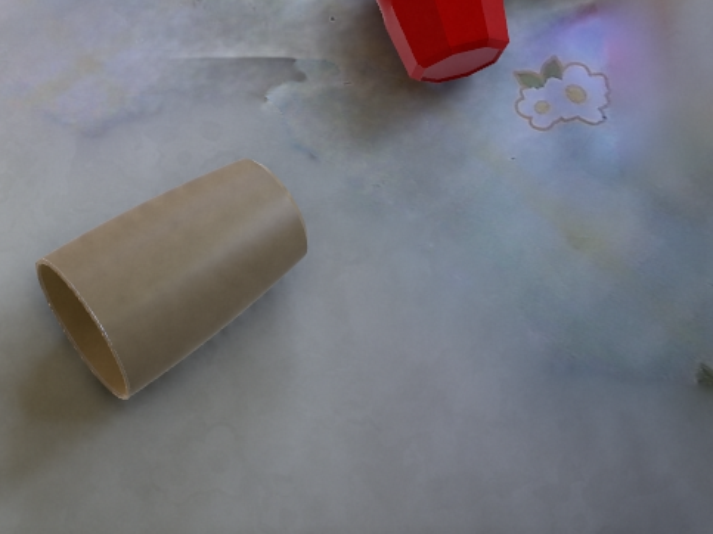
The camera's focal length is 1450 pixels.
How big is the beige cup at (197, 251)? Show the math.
Real span ≈ 12.0 cm
Edge pixels: (68, 338), (288, 191)
Apparent span = √((288 - 68)² + (338 - 191)²) = 265 px
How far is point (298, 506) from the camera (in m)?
0.63
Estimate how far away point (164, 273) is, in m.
0.59
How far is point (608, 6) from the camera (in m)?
0.72
